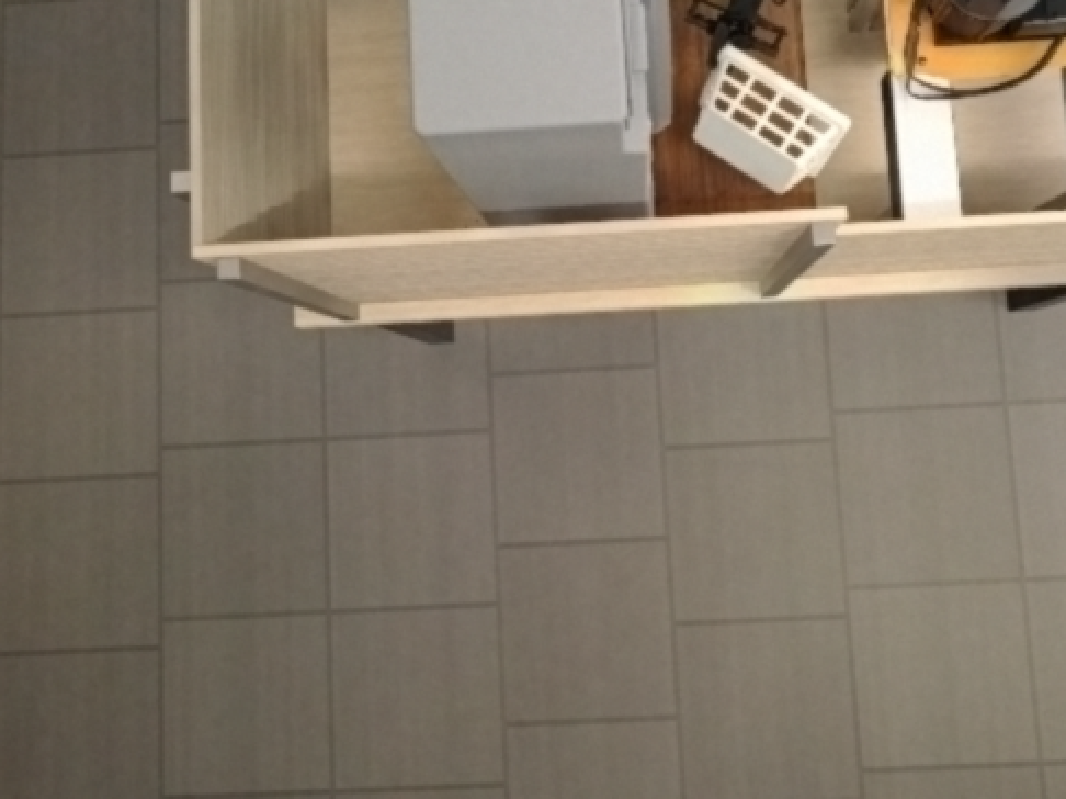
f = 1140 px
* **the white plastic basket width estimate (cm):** 10.0
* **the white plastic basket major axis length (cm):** 14.5
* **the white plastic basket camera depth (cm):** 112.0
